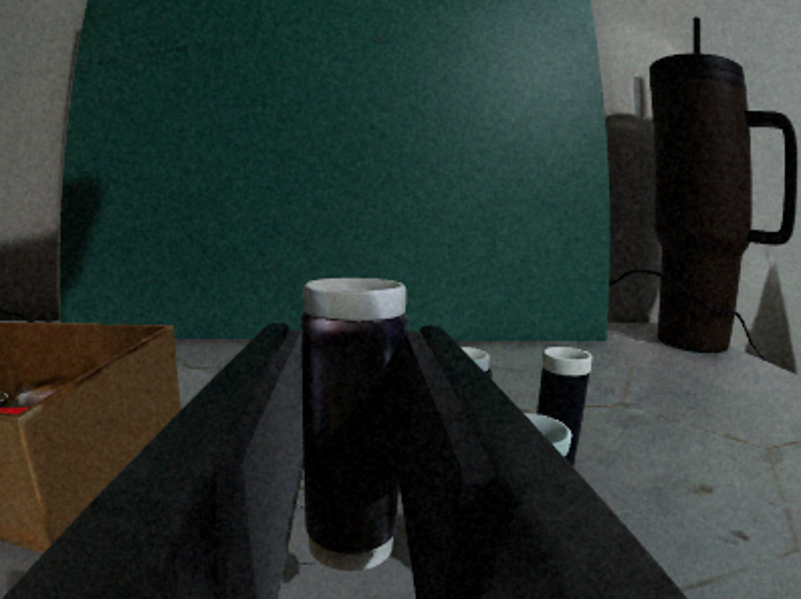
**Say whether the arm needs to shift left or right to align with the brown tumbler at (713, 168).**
Confirmed: right.

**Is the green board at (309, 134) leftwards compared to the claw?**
yes

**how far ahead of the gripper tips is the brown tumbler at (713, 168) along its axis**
10.3 in along the approach axis.

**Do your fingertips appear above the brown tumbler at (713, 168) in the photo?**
No.

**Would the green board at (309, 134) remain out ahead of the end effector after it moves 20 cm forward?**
yes

